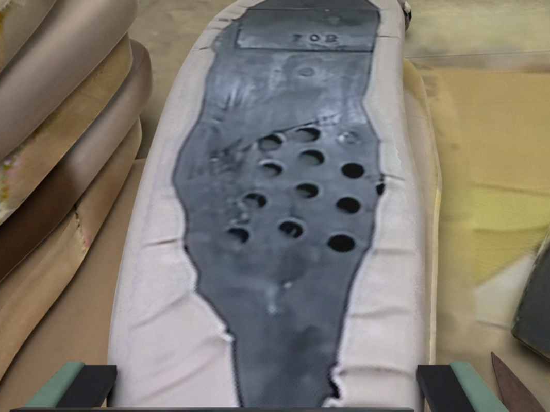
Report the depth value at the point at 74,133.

24.4 cm

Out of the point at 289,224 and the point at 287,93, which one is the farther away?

the point at 287,93

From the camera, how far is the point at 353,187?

20.2 cm

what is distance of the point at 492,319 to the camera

24.2 cm

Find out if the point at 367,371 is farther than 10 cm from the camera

yes

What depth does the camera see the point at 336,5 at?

29.3 cm

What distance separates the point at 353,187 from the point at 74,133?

10.8 cm

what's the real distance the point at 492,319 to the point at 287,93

11.1 cm

